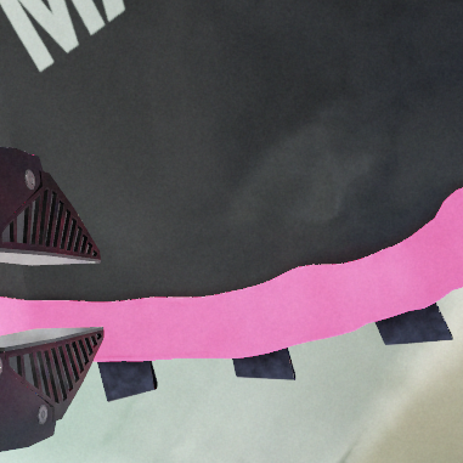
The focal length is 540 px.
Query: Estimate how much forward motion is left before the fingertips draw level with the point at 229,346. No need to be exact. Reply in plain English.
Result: Measured along the approach axis, the fingertips are short of the point at 229,346 by 4 inches.
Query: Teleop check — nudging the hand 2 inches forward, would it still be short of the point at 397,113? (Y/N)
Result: N
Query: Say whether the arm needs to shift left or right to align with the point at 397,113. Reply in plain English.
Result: To bring the tool in line with the point at 397,113, nudge it right.
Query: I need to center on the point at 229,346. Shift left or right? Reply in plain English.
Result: To bring the tool in line with the point at 229,346, nudge it right.
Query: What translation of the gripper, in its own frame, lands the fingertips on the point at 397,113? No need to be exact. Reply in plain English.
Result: Measured from the fingertips in the end effector's frame, the point at 397,113 lies 5 inches to the right, 3 inches up and 1 inch forward.
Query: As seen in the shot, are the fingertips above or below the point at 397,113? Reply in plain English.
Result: The fingertips appear below the point at 397,113 in the shot.
